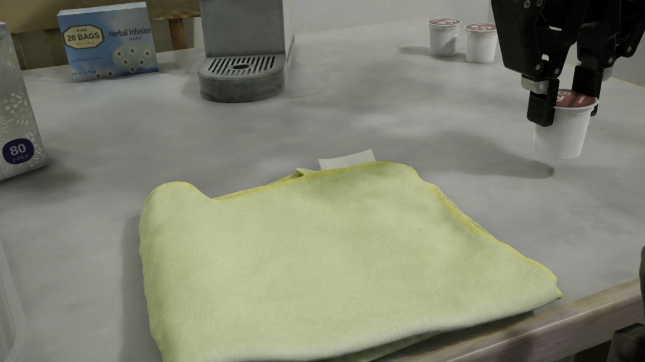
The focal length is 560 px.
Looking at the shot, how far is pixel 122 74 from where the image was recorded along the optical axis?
30.61 inches

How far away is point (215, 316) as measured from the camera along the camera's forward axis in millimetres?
268

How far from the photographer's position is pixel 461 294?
0.293m

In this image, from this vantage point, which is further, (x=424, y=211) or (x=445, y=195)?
(x=445, y=195)

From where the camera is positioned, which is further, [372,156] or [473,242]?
[372,156]

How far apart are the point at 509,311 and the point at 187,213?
0.683ft

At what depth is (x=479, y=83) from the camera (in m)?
0.682

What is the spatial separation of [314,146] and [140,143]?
176 mm

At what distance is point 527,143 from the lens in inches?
20.33

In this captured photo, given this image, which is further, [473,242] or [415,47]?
[415,47]

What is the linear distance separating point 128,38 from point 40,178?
327mm

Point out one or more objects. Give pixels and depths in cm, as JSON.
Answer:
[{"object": "coffee pod", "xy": [563, 132], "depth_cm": 42.7}, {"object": "yellow towel", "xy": [395, 242], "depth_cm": 36.1}, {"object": "drip grille", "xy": [276, 66], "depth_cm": 67.6}, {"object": "drip tray", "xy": [220, 87], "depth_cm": 64.9}]

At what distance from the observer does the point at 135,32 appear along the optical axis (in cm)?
76.1

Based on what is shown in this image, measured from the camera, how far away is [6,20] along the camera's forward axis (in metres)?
0.848

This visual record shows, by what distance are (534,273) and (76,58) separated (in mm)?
668

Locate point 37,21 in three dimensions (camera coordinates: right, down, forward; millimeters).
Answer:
(-443, -248, 867)

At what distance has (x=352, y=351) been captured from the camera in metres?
0.259

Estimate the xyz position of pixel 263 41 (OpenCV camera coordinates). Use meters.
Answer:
(-0.076, -0.180, 0.720)
